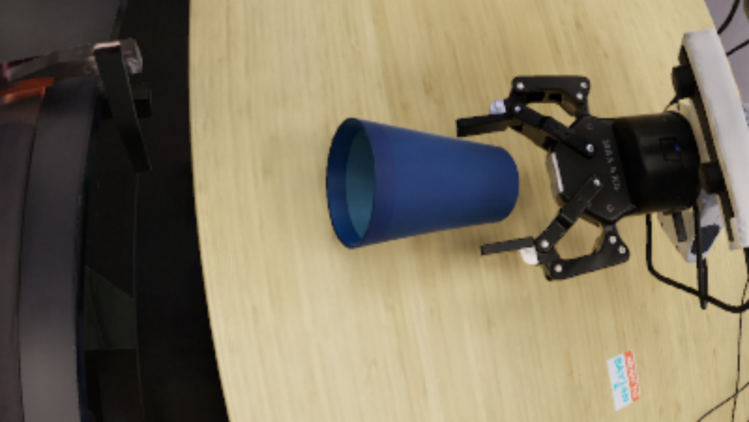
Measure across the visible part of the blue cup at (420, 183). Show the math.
Actual size ≈ 13.9 cm
Edges: (326, 183), (518, 183)
Apparent size = 518 − 326 = 192 px
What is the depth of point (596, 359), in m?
0.43
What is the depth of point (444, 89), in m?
0.40
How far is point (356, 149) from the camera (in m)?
0.34
